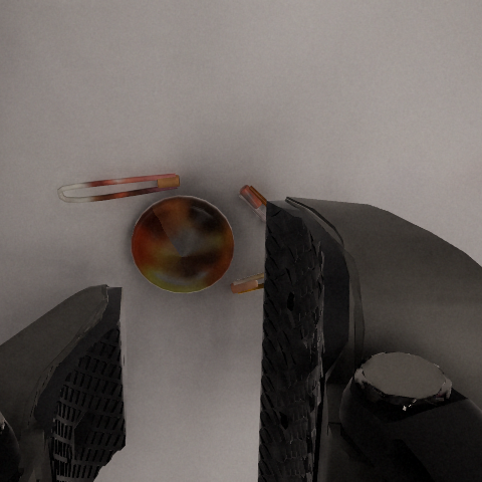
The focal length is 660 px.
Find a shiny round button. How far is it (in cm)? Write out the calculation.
Position in the image: (179, 237)
Edge pixels: (130, 244), (234, 244)
Size in the image = 234 − 130 = 104 px
Physical size ≈ 1.9 cm
Depth = focal length × physical size ÷ size in the image = 660 × 1.9 ÷ 104 = 12.1 cm
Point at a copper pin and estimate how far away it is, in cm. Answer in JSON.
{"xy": [252, 193], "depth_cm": 12.3}
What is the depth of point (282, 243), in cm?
8.1
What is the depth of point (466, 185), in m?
0.125
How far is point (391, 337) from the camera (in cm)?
6.4
